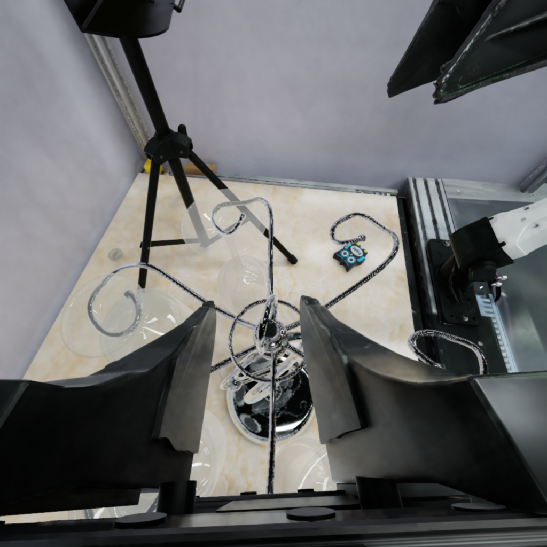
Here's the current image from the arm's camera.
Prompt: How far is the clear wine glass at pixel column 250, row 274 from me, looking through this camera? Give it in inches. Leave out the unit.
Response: 11

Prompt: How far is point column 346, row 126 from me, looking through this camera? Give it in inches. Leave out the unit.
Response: 25

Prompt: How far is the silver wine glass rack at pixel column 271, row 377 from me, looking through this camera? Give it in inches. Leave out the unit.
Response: 7

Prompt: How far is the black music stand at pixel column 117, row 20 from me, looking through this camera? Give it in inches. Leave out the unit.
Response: 5

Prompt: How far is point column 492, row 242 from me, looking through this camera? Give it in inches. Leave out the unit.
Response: 16

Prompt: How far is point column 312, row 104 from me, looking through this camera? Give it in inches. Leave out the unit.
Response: 24

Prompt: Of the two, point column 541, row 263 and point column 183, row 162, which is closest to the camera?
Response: point column 541, row 263

